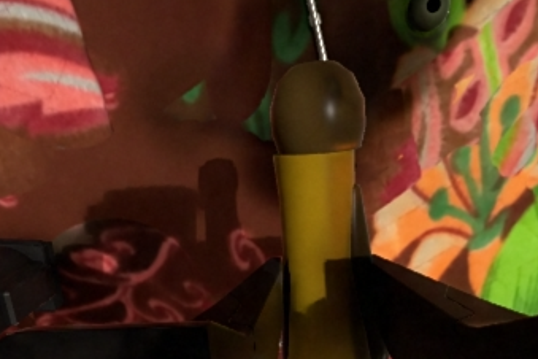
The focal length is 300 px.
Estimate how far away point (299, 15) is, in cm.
19.5
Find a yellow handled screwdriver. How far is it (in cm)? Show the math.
Pixel: (338, 328)
Endpoints: (282, 248), (369, 240)
Span in the image = √((369 − 282)² + (248 − 240)²) = 87 px
Actual span ≈ 2.7 cm
Distance = focal length × actual span ÷ span in the image = 300 × 2.7 ÷ 87 = 9.3 cm
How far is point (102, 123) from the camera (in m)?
0.218
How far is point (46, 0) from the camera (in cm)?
19.6
